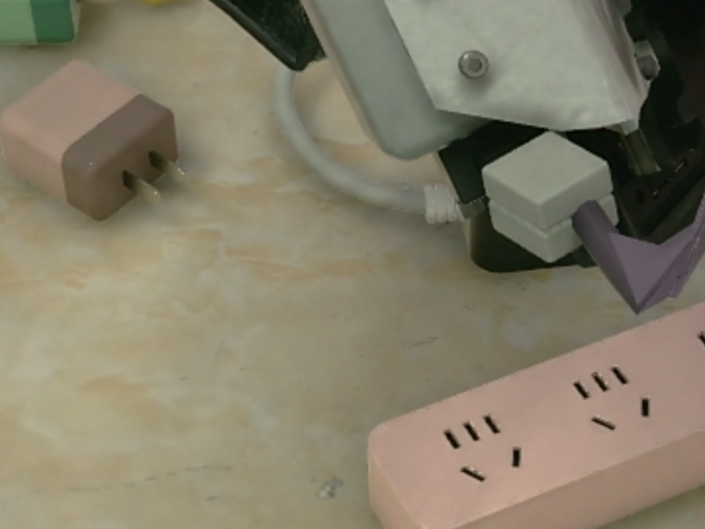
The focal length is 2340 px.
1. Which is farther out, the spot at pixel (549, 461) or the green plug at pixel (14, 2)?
The green plug at pixel (14, 2).
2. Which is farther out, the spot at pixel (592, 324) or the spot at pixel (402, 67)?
The spot at pixel (592, 324).
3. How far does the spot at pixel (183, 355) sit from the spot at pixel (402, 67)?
~30.9 cm.
